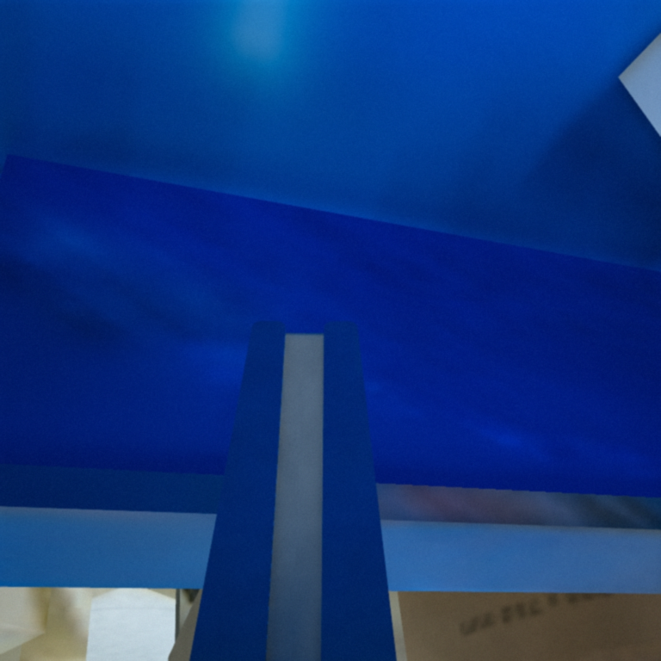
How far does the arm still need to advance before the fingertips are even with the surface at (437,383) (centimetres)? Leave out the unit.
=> 10.2
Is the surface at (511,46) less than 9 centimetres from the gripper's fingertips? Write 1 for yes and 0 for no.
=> 0
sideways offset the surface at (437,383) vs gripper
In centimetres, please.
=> 4.2 to the right
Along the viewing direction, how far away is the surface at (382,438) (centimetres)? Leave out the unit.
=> 23.7
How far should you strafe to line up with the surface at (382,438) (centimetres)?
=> 2.0 to the right
